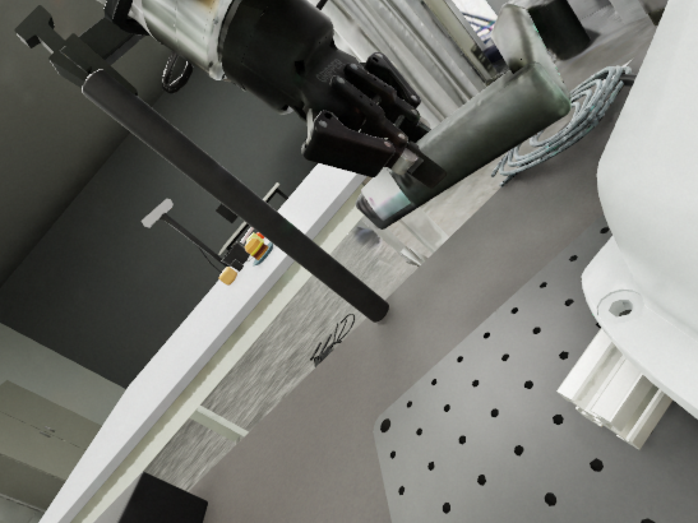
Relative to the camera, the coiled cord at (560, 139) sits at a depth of 0.31 meters.
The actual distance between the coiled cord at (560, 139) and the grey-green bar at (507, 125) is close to 0.13 meters.
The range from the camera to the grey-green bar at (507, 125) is 0.22 meters.
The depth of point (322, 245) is 0.84 meters.
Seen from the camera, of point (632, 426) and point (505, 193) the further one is point (505, 193).
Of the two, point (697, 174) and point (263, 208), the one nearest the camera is point (697, 174).
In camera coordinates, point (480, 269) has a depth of 0.32 meters.
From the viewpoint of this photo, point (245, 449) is 0.45 meters away.
